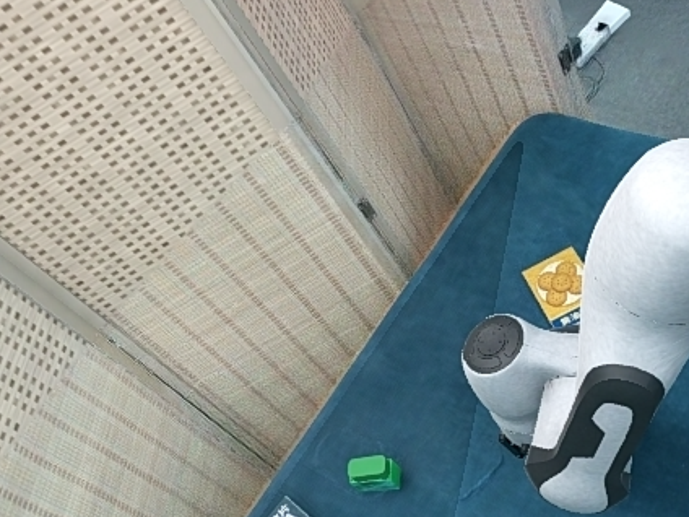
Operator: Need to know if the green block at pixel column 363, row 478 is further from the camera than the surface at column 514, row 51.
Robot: No.
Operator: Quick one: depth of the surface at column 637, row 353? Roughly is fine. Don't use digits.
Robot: Sixty-two centimetres.
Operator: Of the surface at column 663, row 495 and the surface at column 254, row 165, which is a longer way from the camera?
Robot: The surface at column 254, row 165.
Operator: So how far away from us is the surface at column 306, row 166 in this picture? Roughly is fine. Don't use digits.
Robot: One hundred twenty-six centimetres.
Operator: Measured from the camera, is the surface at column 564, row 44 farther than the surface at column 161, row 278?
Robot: Yes.
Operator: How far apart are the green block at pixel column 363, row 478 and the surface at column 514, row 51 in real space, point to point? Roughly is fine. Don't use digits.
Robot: One hundred twenty-one centimetres.
